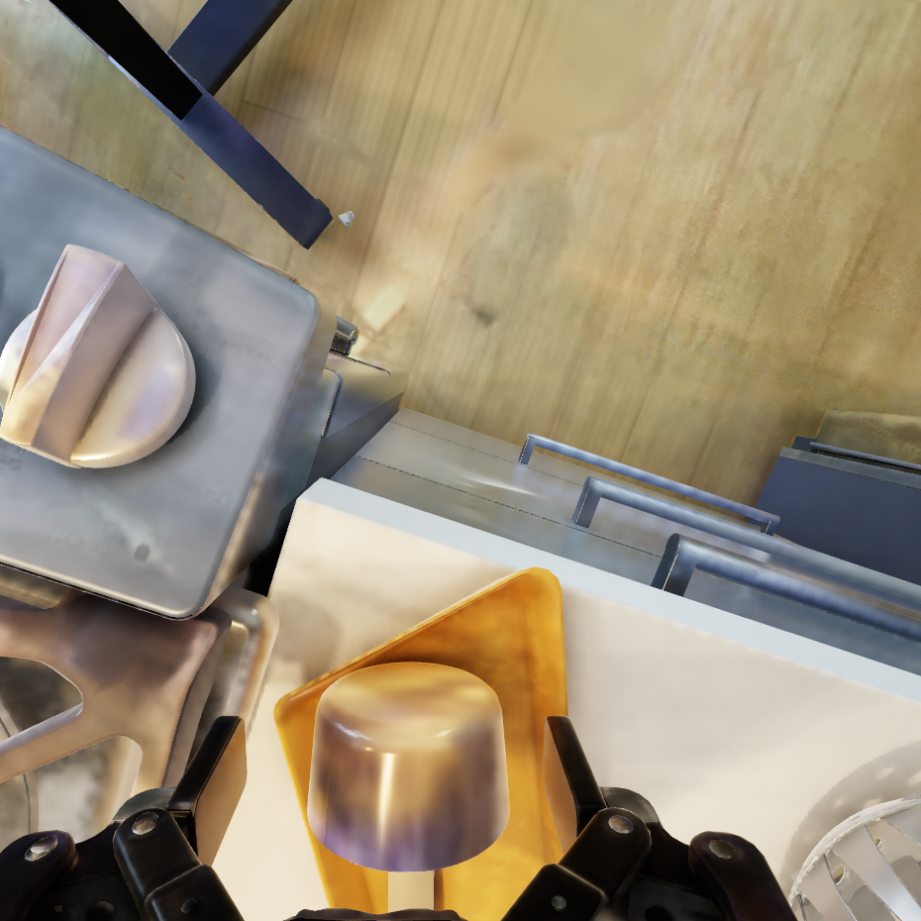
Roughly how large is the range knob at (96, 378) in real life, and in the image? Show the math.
True size ≈ 5.2 cm
Edges: (47, 458), (149, 293)
Size in pixels = √((149 - 47)² + (458 - 293)²) = 194 px
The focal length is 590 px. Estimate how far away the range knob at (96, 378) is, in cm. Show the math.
Depth = focal length × true size / size in pixels = 590 × 5.2 / 194 = 15.8 cm
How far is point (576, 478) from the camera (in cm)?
78.2
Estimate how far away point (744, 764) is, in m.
0.21
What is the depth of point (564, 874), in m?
0.11
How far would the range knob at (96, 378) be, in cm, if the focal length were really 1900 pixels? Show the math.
Depth = focal length × true size / size in pixels = 1900 × 5.2 / 194 = 50.9 cm
